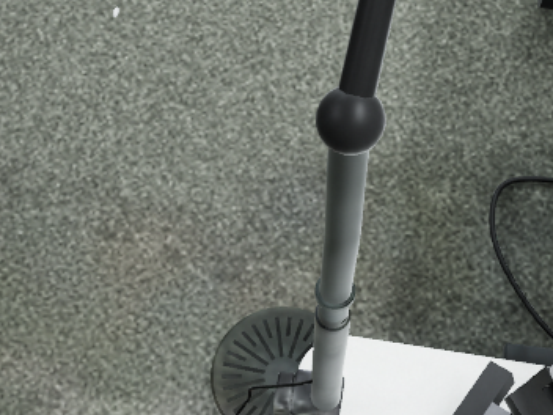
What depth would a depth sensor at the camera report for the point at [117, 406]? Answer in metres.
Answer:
2.05 meters.
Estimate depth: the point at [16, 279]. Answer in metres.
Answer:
2.12 meters.
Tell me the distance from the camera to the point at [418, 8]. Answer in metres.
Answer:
2.30 meters.
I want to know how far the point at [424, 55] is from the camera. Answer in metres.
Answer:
2.26 meters.
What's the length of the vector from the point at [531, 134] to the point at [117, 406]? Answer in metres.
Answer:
0.78 meters.
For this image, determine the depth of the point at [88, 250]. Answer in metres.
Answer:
2.14 meters.
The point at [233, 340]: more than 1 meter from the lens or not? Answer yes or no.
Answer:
Yes.
